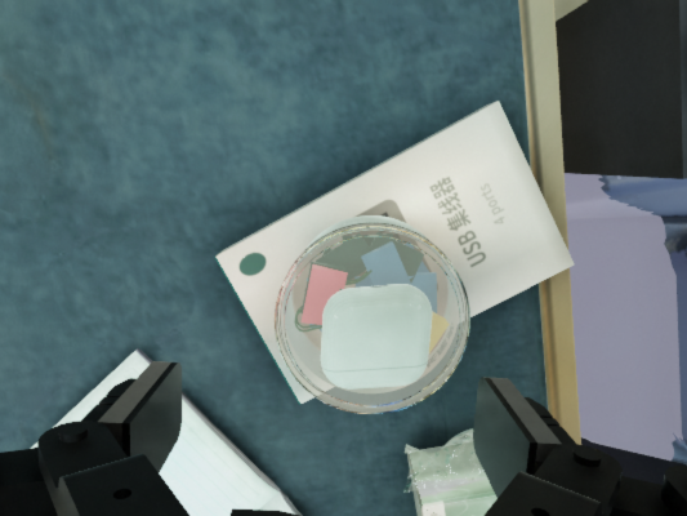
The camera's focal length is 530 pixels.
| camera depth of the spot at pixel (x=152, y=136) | 335mm |
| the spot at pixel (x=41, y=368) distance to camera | 361mm |
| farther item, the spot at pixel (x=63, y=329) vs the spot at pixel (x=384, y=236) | the spot at pixel (x=63, y=329) |
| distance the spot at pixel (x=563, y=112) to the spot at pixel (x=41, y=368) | 488mm |
